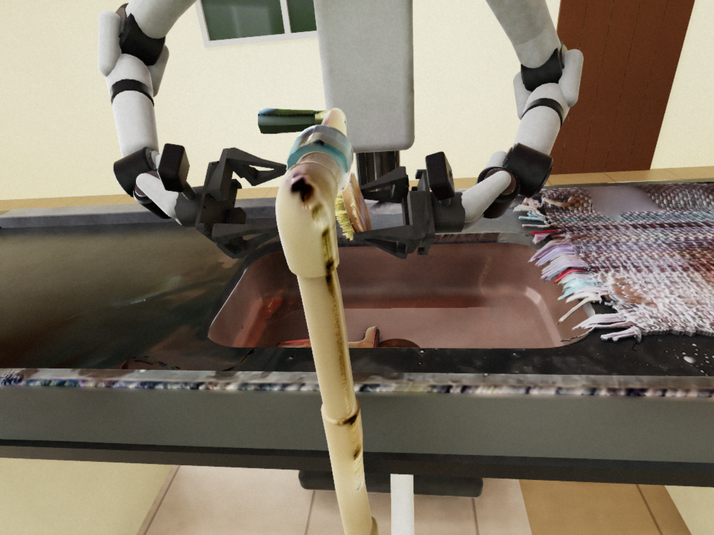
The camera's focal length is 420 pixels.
For the surface at 153,281 versus the beige pipe tap at 320,178, the deeper object is the surface at 153,281.
For the surface at 76,228 versus the surface at 329,430, the deeper object is the surface at 76,228.
For the surface at 361,396 versus the surface at 260,210, the deeper object is the surface at 260,210.
